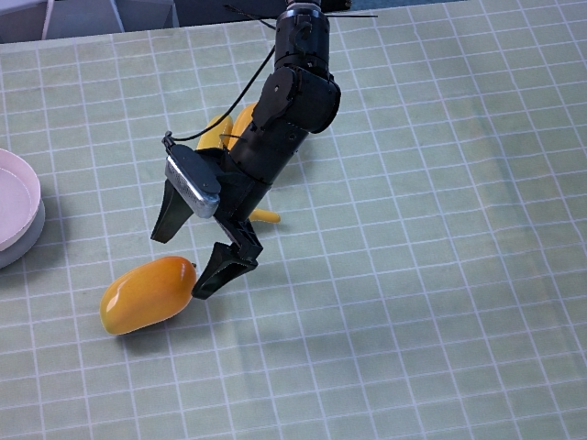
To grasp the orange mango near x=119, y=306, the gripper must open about 0.06 m.
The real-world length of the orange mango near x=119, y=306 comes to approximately 0.11 m.
